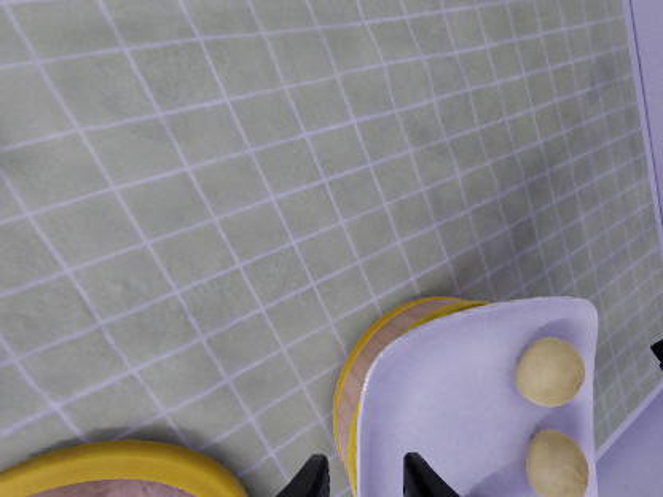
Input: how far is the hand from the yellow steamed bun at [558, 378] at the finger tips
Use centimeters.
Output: 17.0 centimetres
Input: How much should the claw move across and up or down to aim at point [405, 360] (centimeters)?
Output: 2.9 centimetres to the right and 3.2 centimetres up
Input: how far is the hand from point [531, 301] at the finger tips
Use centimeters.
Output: 18.3 centimetres
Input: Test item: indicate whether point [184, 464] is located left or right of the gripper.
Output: left
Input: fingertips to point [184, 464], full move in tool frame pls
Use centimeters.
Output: 13.0 centimetres to the left, 4.4 centimetres down and 10.1 centimetres forward
